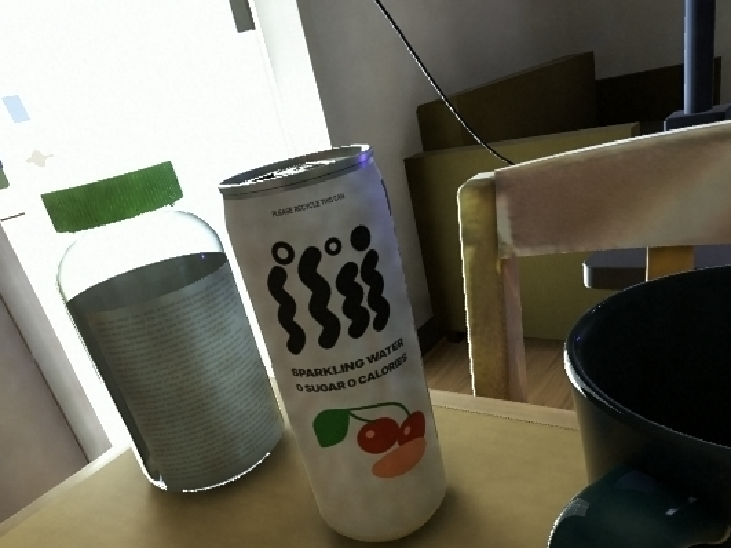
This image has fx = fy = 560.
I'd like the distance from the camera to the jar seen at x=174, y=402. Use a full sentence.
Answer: The estimated depth of the jar seen at x=174, y=402 from the camera is 0.255 meters.
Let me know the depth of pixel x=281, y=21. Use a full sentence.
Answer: Relative to the camera, pixel x=281, y=21 sits at a depth of 1.573 meters.
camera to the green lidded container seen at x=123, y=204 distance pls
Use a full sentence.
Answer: The photo places the green lidded container seen at x=123, y=204 at a depth of 0.240 meters.
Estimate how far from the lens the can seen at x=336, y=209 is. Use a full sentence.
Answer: The can seen at x=336, y=209 sits 0.173 meters from the camera.
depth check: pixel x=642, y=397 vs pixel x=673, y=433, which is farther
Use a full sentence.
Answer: For pixel x=642, y=397 versus pixel x=673, y=433, the deeper object is pixel x=642, y=397.
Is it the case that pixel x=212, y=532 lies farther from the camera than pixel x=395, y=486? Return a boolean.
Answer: True
